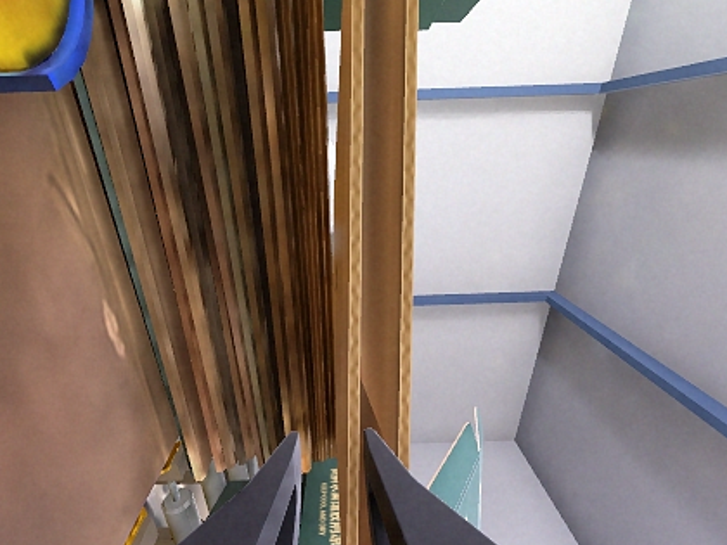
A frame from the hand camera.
The axial distance from the jaws to the brown shipping carton seen at x=317, y=40 is 16.4 cm.
The left-right offset of the flat carton seen at x=302, y=6 with respect to the end effector is 1.5 cm left.
Depth aside, aligning with the brown shipping carton seen at x=317, y=40 needs a move of 0.7 cm left and 14.9 cm up.
The fingertips will meet the flat brown carton seen at x=286, y=244 after a gripper-frame move of 2.9 cm left, 3.4 cm up and 14.7 cm forward.
Compared with the jaws, the spot at pixel x=90, y=191 is off to the left.
